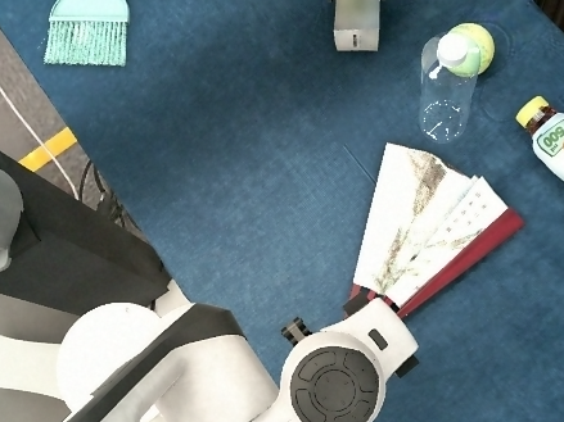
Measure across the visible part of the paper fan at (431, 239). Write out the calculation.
True size ≈ 15.7 cm
Opposite edges: (367, 223), (488, 253)
Apparent size = √((488 − 367)² + (253 − 223)²) = 125 px
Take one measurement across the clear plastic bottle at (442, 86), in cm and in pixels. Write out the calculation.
True size ≈ 5.7 cm
Opposite edges: (421, 86), (473, 88)
Apparent size = √((473 − 421)² + (88 − 86)²) = 52 px
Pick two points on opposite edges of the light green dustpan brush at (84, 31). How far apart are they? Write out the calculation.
True size ≈ 11.8 cm
Opposite edges: (47, 31), (125, 33)
Apparent size = √((125 − 47)² + (33 − 31)²) = 78 px
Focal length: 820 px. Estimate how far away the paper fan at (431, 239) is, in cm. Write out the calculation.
Depth = focal length × true size / apparent size = 820 × 15.7 / 125 = 103.0 cm
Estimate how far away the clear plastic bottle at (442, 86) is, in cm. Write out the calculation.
Depth = focal length × true size / apparent size = 820 × 5.7 / 52 = 89.9 cm
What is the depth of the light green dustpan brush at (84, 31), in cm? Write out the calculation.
Depth = focal length × true size / apparent size = 820 × 11.8 / 78 = 124.1 cm
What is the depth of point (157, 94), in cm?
114.3
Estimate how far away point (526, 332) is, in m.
1.011
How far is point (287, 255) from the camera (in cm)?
107.7
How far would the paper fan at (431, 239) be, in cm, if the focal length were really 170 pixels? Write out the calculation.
Depth = focal length × true size / apparent size = 170 × 15.7 / 125 = 21.4 cm
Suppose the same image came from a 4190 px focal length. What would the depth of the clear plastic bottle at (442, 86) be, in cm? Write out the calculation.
Depth = focal length × true size / apparent size = 4190 × 5.7 / 52 = 459.3 cm
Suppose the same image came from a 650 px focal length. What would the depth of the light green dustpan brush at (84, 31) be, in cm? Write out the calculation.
Depth = focal length × true size / apparent size = 650 × 11.8 / 78 = 98.3 cm
